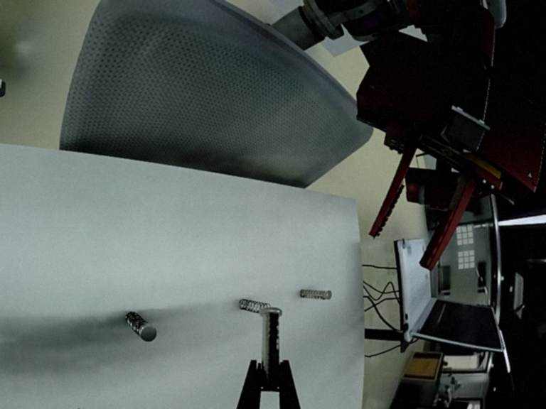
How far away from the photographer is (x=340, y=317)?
517mm

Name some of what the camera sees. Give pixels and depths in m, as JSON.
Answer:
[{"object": "laptop", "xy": [446, 330], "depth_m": 0.429}, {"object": "silver metal pin", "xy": [270, 386], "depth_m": 0.119}]

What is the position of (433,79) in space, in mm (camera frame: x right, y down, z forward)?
(122, -95, 139)

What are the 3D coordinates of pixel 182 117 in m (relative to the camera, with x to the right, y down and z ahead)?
(-0.108, -0.104, 0.261)

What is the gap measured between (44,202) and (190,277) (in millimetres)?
190

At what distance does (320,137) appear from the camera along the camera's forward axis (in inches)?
15.13

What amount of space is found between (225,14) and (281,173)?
31.9 cm

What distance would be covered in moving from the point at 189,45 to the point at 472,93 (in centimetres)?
24.0

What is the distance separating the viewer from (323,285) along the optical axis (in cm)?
47.9

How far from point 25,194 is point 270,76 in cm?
29.6

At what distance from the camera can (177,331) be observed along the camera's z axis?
0.803ft

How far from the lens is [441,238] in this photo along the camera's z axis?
13.6cm

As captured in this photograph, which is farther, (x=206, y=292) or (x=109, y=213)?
(x=206, y=292)

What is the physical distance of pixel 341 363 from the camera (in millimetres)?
497

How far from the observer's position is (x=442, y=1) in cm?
15.8

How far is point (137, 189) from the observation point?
243mm

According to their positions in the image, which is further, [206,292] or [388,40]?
[206,292]

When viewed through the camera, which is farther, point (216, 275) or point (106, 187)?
point (216, 275)
